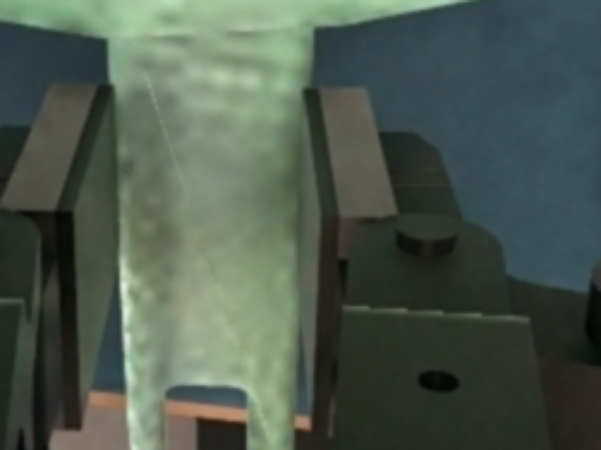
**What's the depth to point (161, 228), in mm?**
About 163 mm from the camera.

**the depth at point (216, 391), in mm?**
It's 243 mm away.

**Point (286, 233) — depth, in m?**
That's 0.164 m.

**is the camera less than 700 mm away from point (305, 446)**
yes

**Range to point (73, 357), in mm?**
Approximately 128 mm.

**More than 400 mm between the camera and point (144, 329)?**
no

